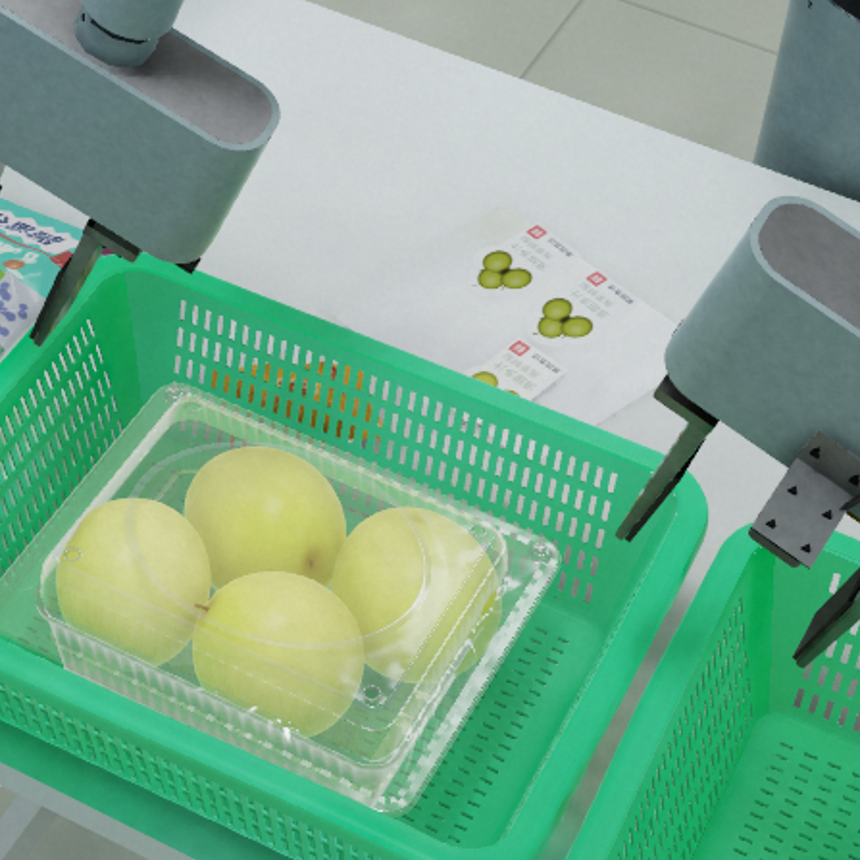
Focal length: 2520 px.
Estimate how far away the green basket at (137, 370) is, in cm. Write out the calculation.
Real size ≈ 25.0 cm
Edge pixels: (156, 792), (371, 338)
Size in the image = √((371 - 156)² + (792 - 338)²) = 502 px
Depth = focal length × real size / size in the image = 2520 × 25.0 / 502 = 125.5 cm
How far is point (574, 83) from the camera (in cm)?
278.1
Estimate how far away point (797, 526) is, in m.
0.966
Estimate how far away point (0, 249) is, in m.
1.426
